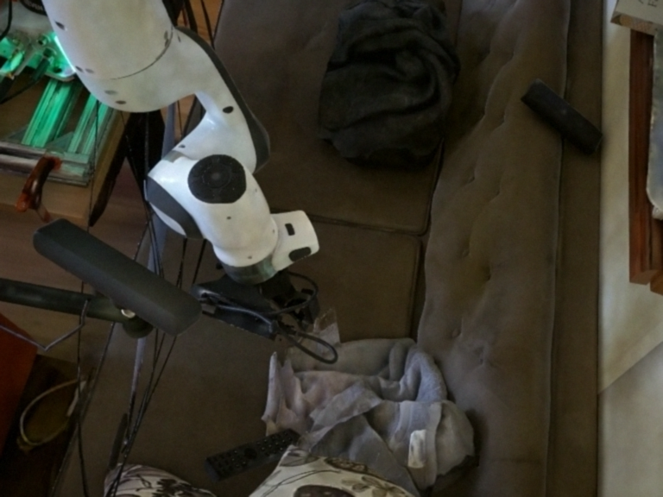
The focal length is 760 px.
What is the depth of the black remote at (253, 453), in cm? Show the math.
Physical size ~ 4.4 cm
Endpoints: (249, 442), (258, 466)
Size in the image = sqrt((258 - 249)**2 + (466 - 442)**2) = 26 px
Distance = focal length * physical size / size in the image = 760 * 4.4 / 26 = 128.6 cm
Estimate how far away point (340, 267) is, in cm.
151.8
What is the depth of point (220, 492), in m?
1.288
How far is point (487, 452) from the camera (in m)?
1.106
